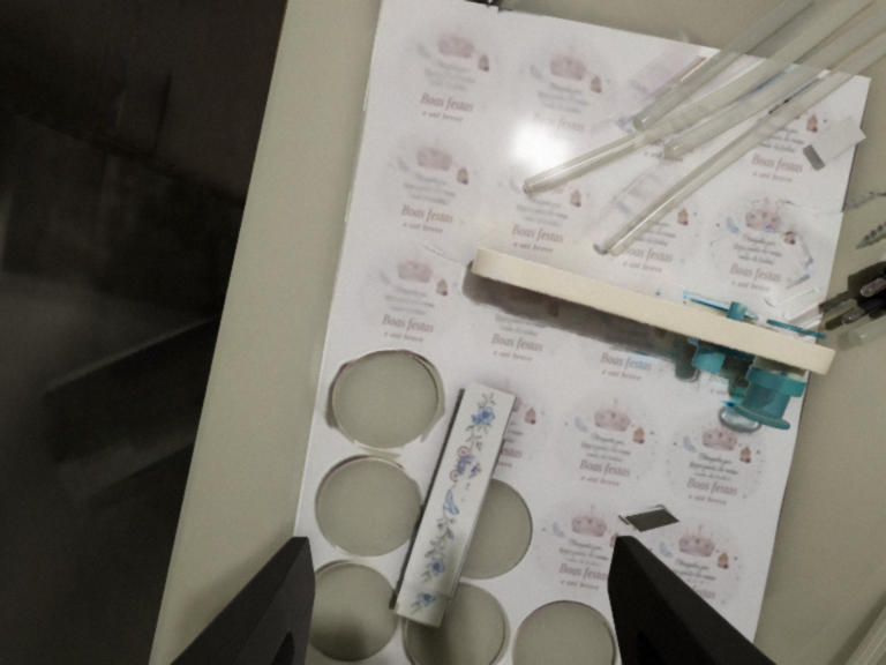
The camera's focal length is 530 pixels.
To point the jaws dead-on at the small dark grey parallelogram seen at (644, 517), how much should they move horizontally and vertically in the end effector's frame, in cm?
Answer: You'd move 8.4 cm right and 9.2 cm down.
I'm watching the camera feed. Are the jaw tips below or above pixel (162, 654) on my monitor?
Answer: The jaw tips appear above pixel (162, 654) in the picture.
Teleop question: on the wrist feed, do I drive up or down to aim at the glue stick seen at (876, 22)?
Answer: Move the hand up.
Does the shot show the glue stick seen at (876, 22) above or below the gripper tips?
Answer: In the shot, the glue stick seen at (876, 22) is above the gripper tips.
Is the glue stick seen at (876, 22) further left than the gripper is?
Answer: no
